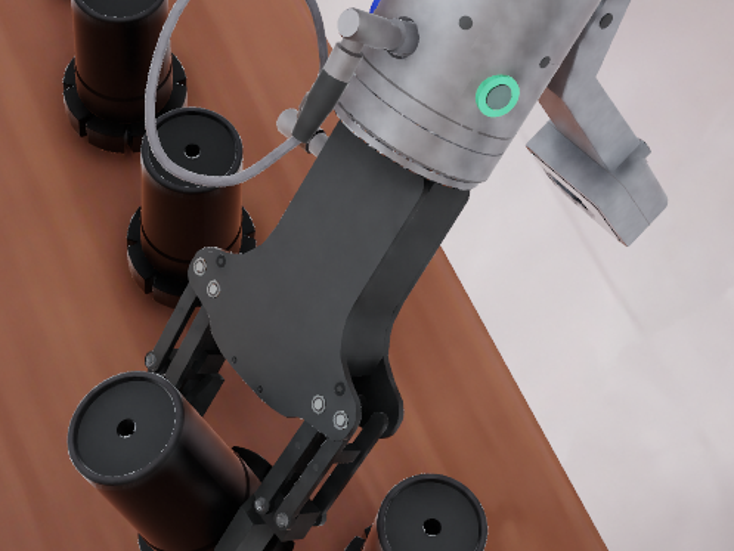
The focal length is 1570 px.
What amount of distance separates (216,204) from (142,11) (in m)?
0.091

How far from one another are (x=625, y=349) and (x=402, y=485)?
101.5cm

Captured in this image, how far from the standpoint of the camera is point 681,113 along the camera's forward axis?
5.532 ft

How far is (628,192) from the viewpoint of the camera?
1.853ft

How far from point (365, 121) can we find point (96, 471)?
0.139 metres

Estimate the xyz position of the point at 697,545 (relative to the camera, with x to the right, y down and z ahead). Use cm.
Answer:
(30.8, 25.2, 146.5)

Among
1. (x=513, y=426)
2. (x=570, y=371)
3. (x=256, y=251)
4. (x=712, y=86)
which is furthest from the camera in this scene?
(x=712, y=86)

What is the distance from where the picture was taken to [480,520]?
0.562 metres

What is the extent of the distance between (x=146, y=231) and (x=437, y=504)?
0.590ft

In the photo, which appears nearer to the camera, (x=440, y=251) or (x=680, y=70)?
(x=440, y=251)

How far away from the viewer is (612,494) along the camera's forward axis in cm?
147.9

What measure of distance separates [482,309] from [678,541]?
0.291 m

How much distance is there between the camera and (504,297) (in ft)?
5.124

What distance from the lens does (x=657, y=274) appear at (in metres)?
1.593

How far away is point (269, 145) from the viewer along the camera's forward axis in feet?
2.407

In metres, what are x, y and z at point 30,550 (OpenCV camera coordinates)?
(-0.135, 0.110, 0.636)

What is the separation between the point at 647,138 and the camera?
1.667 metres

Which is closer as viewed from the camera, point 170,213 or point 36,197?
point 170,213

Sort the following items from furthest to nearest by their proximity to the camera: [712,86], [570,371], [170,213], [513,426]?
[712,86] > [570,371] > [513,426] > [170,213]

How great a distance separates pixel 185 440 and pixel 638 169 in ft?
0.622

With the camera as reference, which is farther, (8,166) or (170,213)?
(8,166)

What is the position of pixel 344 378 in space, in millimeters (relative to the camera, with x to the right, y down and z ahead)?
(-7, 32, 494)

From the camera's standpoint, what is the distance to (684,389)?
1537 millimetres
